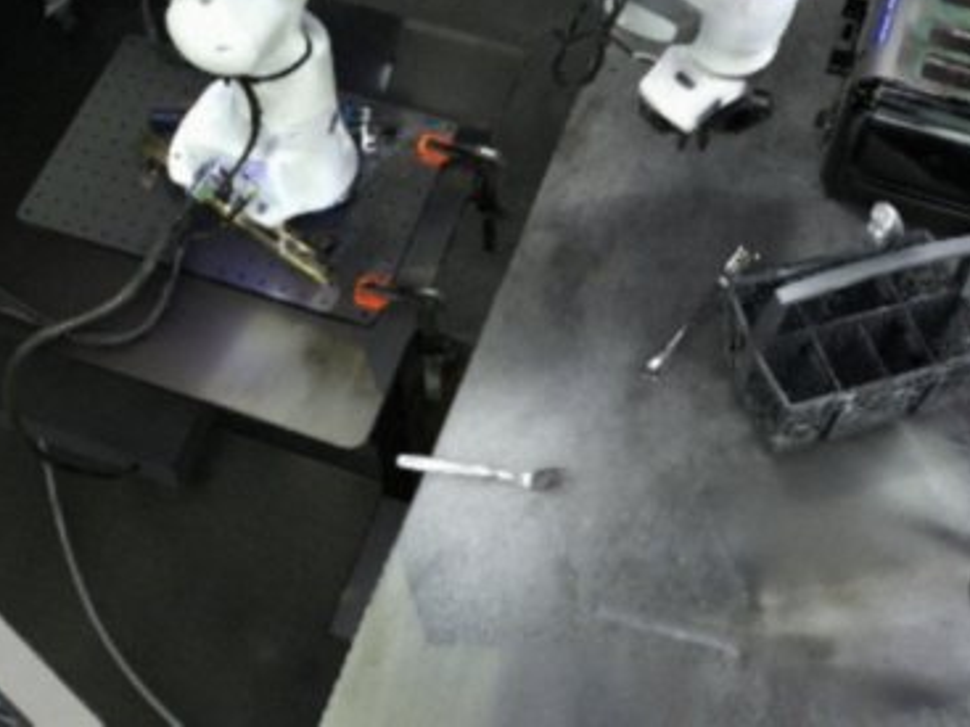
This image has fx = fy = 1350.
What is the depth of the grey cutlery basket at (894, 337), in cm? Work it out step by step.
True size ≈ 18.2 cm
Edge pixels: (840, 251), (889, 422)
Size in the image = √((889 - 840)² + (422 - 251)²) = 178 px
Depth = focal length · true size / size in the image = 1350 · 18.2 / 178 = 138.0 cm
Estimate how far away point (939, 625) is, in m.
1.287
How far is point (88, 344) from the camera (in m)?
1.539
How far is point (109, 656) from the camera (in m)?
2.249
